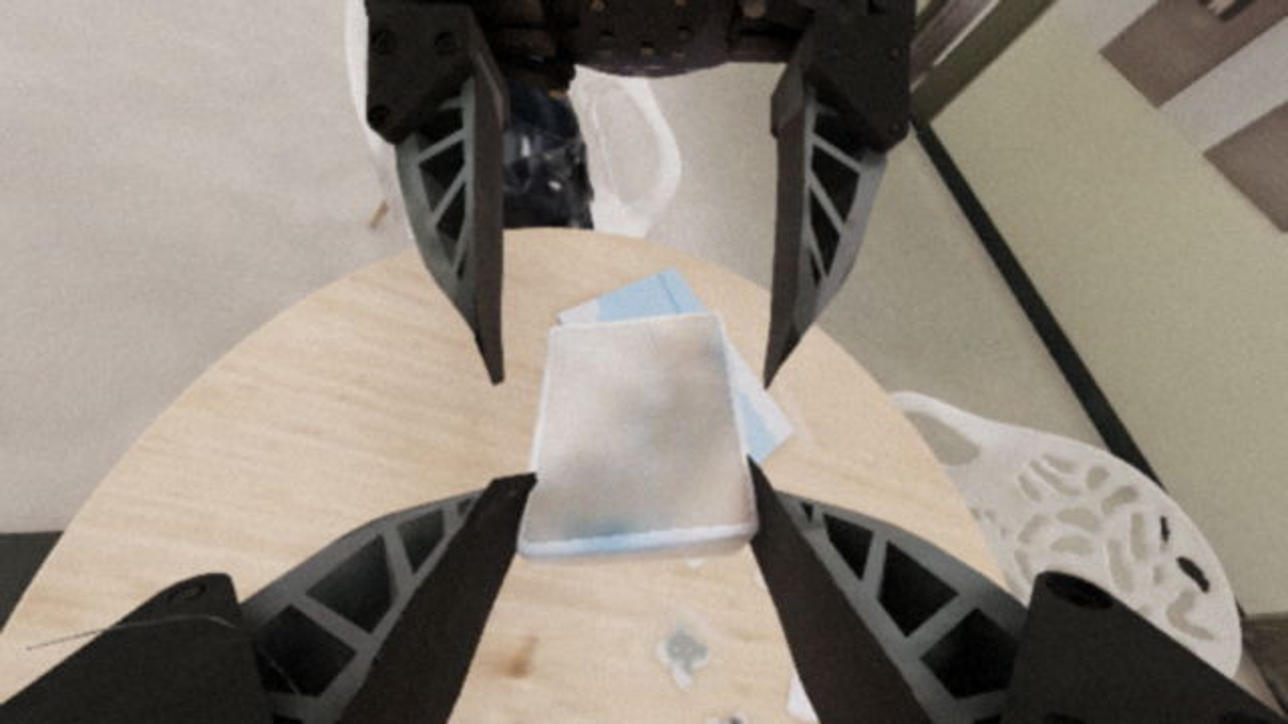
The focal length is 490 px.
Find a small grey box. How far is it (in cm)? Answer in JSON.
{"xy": [659, 489], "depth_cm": 10.8}
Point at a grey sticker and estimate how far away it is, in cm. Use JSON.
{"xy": [695, 656], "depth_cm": 42.5}
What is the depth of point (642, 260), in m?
0.653
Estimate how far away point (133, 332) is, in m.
1.027
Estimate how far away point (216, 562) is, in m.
0.317
